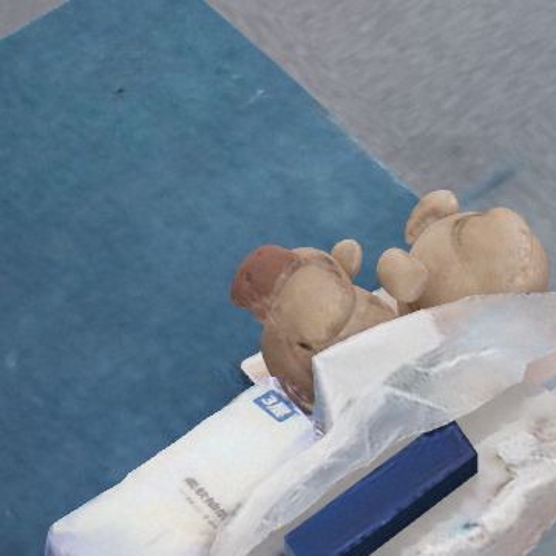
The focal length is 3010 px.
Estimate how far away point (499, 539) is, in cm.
222.2
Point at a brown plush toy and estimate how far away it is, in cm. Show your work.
Location: (289, 283)
Opposite edges: (261, 338), (517, 213)
Size in pixels = sqrt((517 - 261)^2 + (338 - 213)^2) = 285 px
Physical size: about 22.2 cm
Distance = focal length * physical size / size in pixels = 3010 * 22.2 / 285 = 234.5 cm
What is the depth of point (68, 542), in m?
2.208
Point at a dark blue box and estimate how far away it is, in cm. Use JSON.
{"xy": [440, 496], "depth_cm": 222.4}
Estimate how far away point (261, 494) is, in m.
2.217
